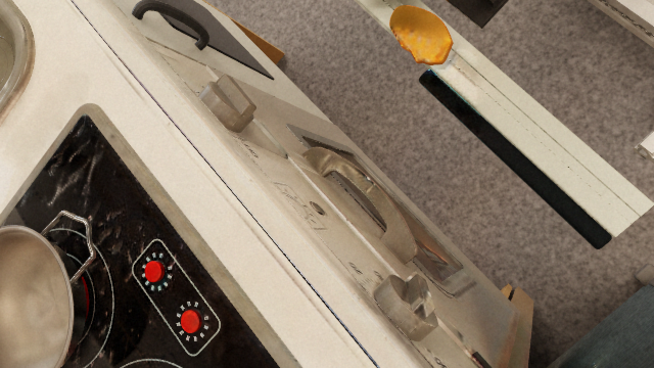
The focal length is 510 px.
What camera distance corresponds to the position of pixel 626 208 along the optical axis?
0.208 metres

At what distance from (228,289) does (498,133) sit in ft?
0.525

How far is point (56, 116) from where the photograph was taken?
13.45 inches

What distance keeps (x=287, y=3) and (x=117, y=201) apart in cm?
79.8

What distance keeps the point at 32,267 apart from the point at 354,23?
0.762 meters

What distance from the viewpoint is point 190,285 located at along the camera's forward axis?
0.938ft

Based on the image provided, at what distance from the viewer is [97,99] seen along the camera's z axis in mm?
328

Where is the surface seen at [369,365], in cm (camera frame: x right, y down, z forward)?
(2.1, 8.8, 24.8)

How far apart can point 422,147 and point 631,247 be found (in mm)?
353

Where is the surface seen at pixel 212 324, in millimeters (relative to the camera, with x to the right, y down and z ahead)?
(-63, 77, 279)

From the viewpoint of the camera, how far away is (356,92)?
3.108 ft

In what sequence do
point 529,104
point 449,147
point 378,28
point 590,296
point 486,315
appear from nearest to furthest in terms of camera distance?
point 529,104 → point 486,315 → point 590,296 → point 449,147 → point 378,28

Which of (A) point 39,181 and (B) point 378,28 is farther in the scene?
(B) point 378,28

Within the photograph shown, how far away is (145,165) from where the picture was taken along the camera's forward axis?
30.9cm

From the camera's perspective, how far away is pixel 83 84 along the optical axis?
13.15 inches

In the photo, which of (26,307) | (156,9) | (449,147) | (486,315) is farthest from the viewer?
(449,147)

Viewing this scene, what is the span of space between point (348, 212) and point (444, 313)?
0.338 feet

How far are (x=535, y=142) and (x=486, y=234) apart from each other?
2.135 ft

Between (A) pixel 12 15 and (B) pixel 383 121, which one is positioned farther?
(B) pixel 383 121

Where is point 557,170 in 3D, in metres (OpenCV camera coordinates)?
(0.099, -0.006, 0.218)

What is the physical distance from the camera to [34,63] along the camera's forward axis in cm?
35.3

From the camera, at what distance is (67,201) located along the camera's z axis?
0.327 metres

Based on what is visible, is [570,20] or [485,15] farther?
[570,20]
